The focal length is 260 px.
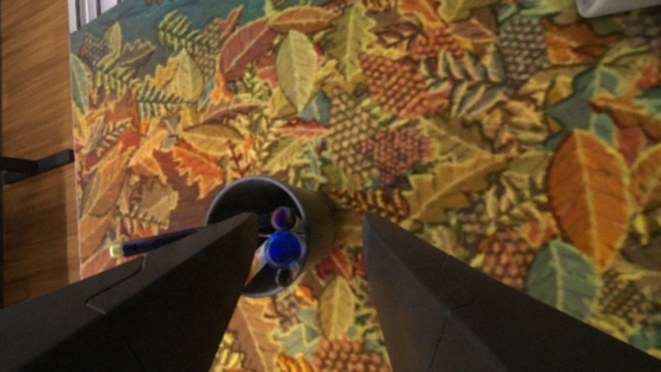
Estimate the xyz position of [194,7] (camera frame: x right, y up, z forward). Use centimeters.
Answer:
(-16.6, 21.9, 32.3)

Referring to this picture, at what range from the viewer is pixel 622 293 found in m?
0.18

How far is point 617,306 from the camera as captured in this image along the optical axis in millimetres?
184

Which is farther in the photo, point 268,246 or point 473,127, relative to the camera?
point 473,127

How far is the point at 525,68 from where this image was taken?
0.699 ft

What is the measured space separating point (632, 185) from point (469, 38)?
0.16 metres

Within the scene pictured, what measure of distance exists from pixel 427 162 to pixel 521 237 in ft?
0.30

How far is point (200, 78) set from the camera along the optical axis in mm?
311

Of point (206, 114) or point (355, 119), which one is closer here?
point (355, 119)

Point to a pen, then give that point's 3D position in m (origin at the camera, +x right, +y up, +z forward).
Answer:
(284,217), at (-0.021, -0.014, 0.119)

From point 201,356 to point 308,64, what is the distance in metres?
0.27

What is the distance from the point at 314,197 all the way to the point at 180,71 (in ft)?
0.81

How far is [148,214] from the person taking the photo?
0.32 meters

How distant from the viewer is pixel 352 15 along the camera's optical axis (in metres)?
0.26

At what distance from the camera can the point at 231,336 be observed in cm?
27.1

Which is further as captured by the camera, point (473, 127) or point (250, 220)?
point (473, 127)

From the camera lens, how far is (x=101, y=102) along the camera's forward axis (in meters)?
0.36

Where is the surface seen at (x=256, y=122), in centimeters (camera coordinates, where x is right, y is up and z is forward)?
(-8.0, 6.8, 28.4)
